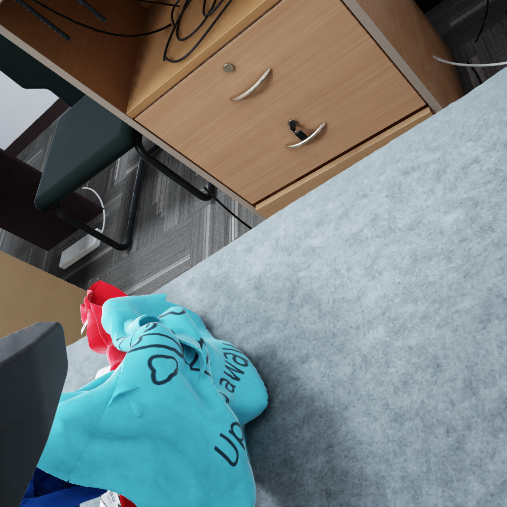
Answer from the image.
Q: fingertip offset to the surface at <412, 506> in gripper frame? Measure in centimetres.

right 9.2; down 21.3; forward 18.6

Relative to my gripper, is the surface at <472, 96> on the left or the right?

right

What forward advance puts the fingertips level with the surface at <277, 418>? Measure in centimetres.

29.3

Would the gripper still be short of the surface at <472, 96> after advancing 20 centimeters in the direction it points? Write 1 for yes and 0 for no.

1

